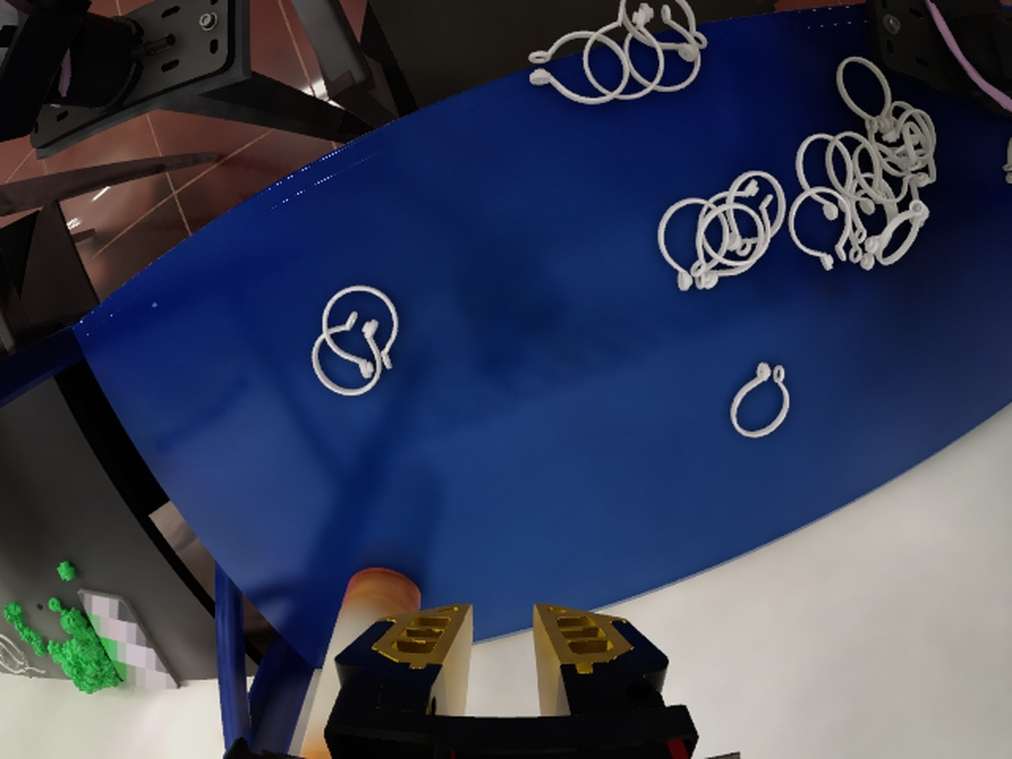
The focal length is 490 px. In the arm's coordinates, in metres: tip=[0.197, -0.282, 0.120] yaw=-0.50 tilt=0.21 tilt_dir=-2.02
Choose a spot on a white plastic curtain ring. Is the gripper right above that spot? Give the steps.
White plastic curtain ring: pixel (318, 370)
Where the gripper would land: (501, 409)
Gap right in the image ≈ -0.117 m
Gap up in the image ≈ 0.029 m
Image right, in the arm's axes = (cos(yaw), sin(yaw)) = (cos(-0.50), sin(-0.50)) = (0.878, -0.479)
Image up, in the arm's axes = (-sin(yaw), cos(yaw)) = (0.479, 0.878)
Move = gap right × image right + gap up × image up = -0.117 × (0.878, -0.479) + 0.029 × (0.479, 0.878) = (-0.089, 0.082) m
Goal = tip + move = (0.197, -0.282) + (-0.089, 0.082) = (0.108, -0.200) m
Distance to move = √((-0.089)² + 0.082²) = 0.121 m
Lined up (within 0.02 m)? 0.121 ≥ 0.02, so no
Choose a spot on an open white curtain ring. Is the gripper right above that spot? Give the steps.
Open white curtain ring: pixel (541, 75)
Where the gripper would land: (501, 409)
Gap right in the image ≈ 0.021 m
Gap up in the image ≈ 0.202 m
Image right, in the arm's axes = (cos(yaw), sin(yaw)) = (cos(-0.50), sin(-0.50)) = (0.878, -0.479)
Image up, in the arm's axes = (-sin(yaw), cos(yaw)) = (0.479, 0.878)
Move = gap right × image right + gap up × image up = 0.021 × (0.878, -0.479) + 0.202 × (0.479, 0.878) = (0.115, 0.167) m
Goal = tip + move = (0.197, -0.282) + (0.115, 0.167) = (0.312, -0.115) m
Distance to move = √(0.115² + 0.167²) = 0.203 m
Lined up (within 0.02 m)? 0.203 ≥ 0.02, so no
